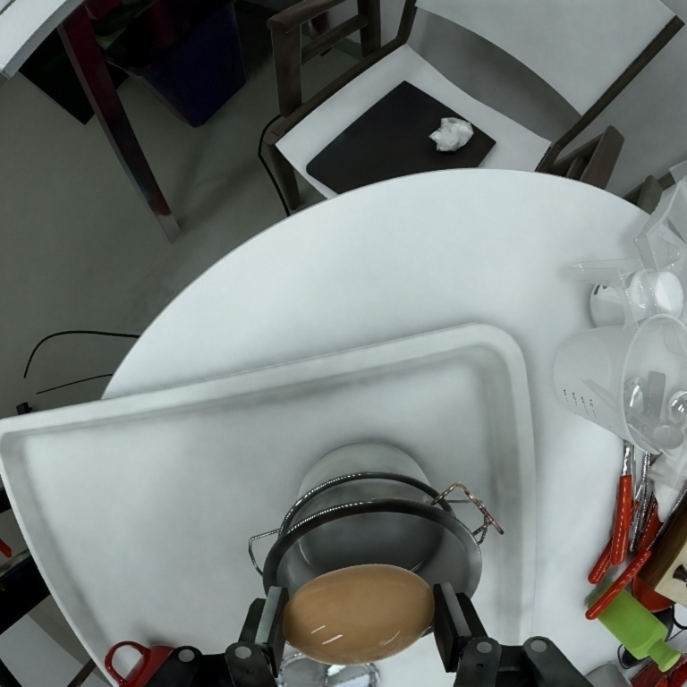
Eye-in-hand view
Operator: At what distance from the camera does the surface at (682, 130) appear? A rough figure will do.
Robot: 0.41 metres
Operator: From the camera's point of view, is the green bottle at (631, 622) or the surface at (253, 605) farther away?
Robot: The green bottle at (631, 622)
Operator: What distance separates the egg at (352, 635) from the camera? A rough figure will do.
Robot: 0.09 metres
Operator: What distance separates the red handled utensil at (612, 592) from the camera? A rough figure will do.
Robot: 0.20 metres
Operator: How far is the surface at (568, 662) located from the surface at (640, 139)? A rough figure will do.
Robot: 0.97 metres
